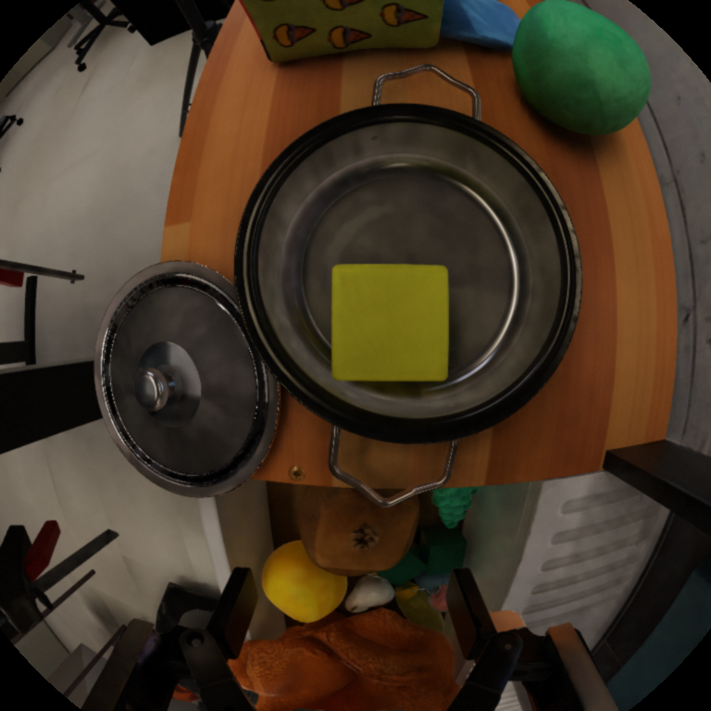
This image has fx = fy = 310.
Guess how far the small steel pan seen at (368,158) is from the lens. 95 mm
More than 47 mm between the camera and the surface at (313,72)? yes
Depth difference? the steel pot lid seen at (190,324) vs. the yellow block seen at (404,318). 34 mm
What's the distance from my viewpoint to the green ball seen at (592,98)? 58 mm
The surface at (457,273) vs the surface at (78,568): is the first one nearer the camera? yes
How far into the scene is the surface at (392,201), counting from the camera? 101 mm
Could you figure out which of the surface at (45,405) and the surface at (442,660) is farther away? the surface at (45,405)
